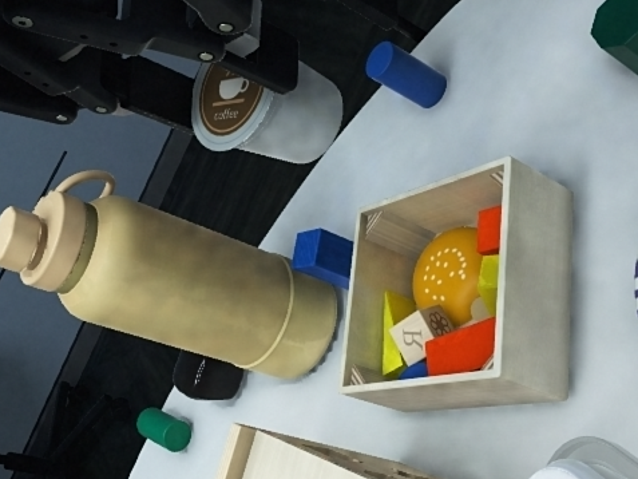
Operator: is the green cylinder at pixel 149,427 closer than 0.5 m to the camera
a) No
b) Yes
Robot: a) No
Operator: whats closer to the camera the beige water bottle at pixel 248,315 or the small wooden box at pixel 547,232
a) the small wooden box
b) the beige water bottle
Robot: a) the small wooden box
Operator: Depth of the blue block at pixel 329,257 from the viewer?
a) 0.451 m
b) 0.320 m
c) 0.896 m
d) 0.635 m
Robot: d) 0.635 m
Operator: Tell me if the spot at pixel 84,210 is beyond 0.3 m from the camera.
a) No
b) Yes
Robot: b) Yes
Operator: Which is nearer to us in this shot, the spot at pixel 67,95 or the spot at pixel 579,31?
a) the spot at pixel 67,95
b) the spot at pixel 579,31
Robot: a) the spot at pixel 67,95
